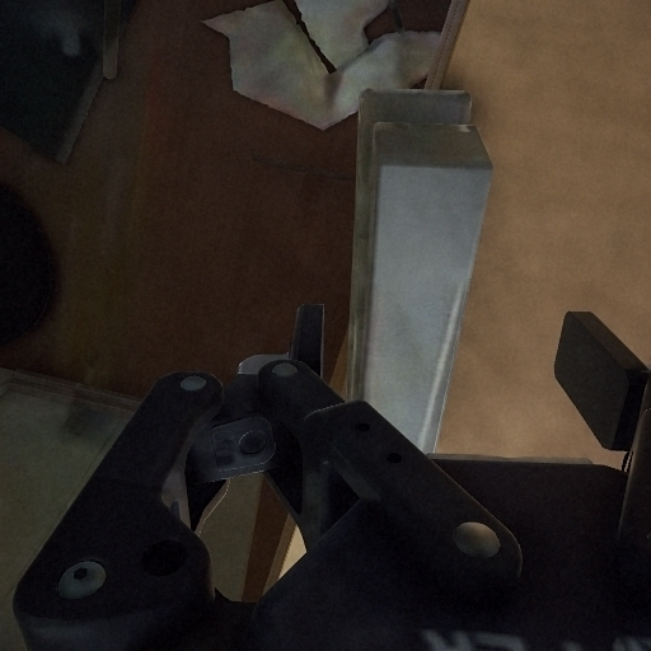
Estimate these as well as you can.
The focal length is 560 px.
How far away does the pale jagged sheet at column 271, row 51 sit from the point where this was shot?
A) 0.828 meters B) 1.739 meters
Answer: A
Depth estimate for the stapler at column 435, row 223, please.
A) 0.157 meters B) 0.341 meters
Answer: A
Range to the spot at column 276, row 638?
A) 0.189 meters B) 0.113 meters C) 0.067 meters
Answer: C
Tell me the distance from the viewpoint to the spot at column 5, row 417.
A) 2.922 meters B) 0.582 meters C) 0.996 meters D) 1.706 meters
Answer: C
